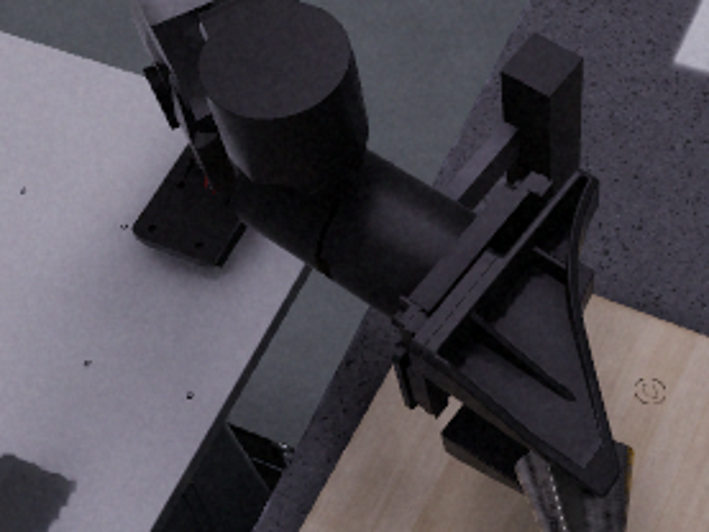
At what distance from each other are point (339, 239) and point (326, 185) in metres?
0.025

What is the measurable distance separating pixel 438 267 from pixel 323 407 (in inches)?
9.38

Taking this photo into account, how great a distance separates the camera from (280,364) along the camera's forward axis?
5.422ft

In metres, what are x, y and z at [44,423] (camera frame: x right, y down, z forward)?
(-0.206, 0.105, 0.808)

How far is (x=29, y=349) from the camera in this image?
84.0 cm

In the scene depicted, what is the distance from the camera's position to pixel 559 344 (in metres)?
0.425

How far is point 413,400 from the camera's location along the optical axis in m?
0.474

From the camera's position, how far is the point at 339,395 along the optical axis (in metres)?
0.663

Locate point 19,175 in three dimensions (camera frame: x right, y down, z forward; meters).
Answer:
(-0.256, -0.071, 0.924)

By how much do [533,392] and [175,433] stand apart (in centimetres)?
41.8

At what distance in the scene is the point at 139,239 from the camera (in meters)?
0.851

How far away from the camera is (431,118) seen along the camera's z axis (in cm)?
183.8

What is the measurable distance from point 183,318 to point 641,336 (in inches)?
13.60

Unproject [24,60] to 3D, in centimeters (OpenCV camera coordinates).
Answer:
(-27.0, -17.1, 98.8)

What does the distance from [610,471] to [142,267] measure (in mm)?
525

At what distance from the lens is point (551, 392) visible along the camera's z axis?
41.6 cm

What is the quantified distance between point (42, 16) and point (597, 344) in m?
1.677

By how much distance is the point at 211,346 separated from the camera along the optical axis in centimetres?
81.8
